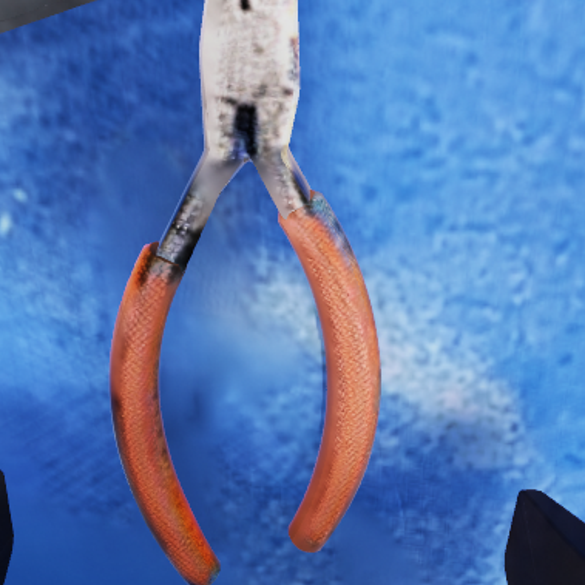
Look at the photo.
How distant is the point at (513,562) from the point at (204,121) (cm)? No need to be exact.
Answer:
8 centimeters
How far is the red handled pliers at (263,114) from me, looking through this camera (cm)? No need to be exact.
Answer:
12 centimeters
Need depth of the point at (219,104) from the camera. Use cm. No need to be exact.
Answer:
12 centimeters
How far back from the lens is the point at (513,562) (cm)? No need to be exact.
Answer:
11 centimeters
camera to the point at (233,13) distance pls
Use cm. No need to be exact.
Answer:
11 centimeters
